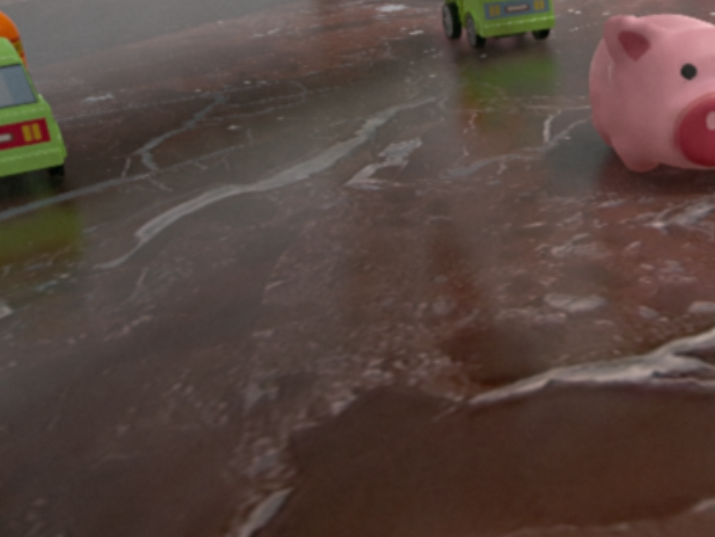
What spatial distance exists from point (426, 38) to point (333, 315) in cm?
24.1

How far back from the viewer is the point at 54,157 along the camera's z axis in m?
0.229

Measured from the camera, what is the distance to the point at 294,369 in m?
0.135

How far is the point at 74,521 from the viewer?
10.9 cm

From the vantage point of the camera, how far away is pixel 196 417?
0.127 m

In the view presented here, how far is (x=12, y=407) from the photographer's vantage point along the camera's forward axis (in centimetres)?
13.6

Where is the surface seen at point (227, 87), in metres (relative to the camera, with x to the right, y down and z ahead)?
(-0.040, -0.057, 0.323)

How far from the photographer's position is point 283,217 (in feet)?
0.640

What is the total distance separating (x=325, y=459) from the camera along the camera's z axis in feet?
0.373

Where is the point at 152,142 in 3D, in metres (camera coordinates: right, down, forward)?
(-0.052, -0.032, 0.264)

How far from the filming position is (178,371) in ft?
0.457

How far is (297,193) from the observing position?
0.209m

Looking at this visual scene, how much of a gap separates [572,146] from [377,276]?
3.01 inches

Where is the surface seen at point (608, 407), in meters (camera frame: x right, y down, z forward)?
(0.029, 0.016, 0.116)

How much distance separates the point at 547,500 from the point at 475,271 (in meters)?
0.062
